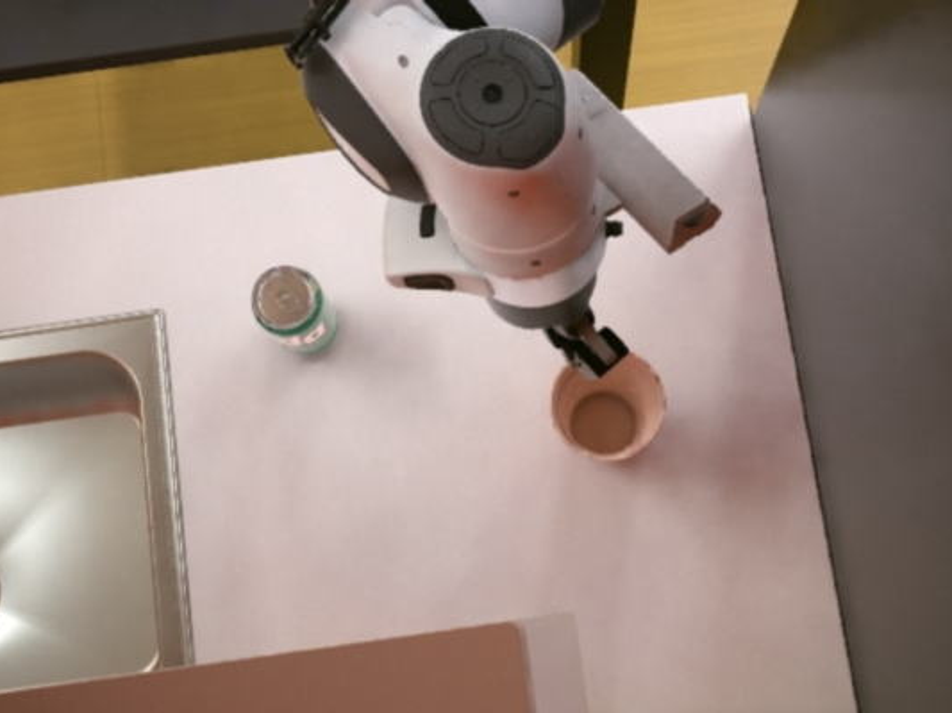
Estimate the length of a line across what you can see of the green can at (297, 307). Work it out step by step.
Real size ≈ 5.3 cm
Endpoints: (271, 334), (319, 286)
Size in pixels = √((319 - 271)² + (334 - 286)²) = 68 px
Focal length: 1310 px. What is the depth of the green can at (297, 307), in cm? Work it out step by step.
Distance = focal length · real size / size in pixels = 1310 · 5.3 / 68 = 102.1 cm
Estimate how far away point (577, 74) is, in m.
0.81
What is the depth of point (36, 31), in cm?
116.9
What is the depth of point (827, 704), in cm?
104.5
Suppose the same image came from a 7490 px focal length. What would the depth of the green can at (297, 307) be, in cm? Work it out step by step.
Distance = focal length · real size / size in pixels = 7490 · 5.3 / 68 = 583.8 cm
